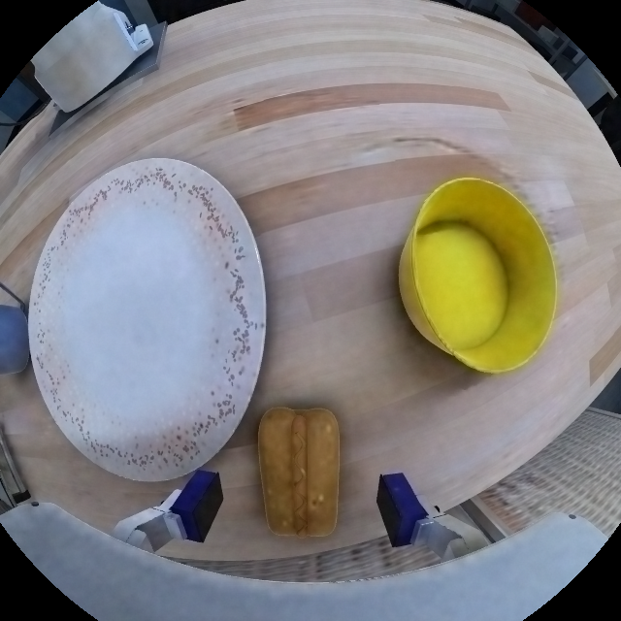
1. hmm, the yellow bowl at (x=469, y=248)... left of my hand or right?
right
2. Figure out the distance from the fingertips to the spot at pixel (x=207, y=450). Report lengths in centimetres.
7
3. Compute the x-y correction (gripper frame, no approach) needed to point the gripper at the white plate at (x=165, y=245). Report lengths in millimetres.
101 to the left, 139 up
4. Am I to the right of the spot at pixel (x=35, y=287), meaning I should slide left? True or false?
true
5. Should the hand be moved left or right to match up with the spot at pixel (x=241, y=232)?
left
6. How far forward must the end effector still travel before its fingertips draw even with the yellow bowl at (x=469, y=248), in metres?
0.06
